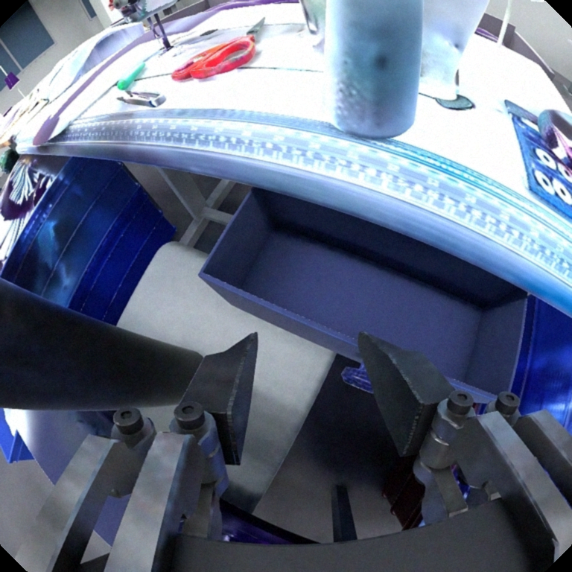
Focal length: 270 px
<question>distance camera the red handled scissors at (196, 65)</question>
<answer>about 19.9 cm</answer>
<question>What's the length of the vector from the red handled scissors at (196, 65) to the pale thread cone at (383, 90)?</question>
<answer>about 21.4 cm</answer>
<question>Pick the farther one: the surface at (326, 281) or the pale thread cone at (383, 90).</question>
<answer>the surface at (326, 281)</answer>
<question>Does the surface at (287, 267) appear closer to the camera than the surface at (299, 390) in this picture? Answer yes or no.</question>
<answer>yes</answer>
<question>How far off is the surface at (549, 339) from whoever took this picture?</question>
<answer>about 27.6 cm</answer>
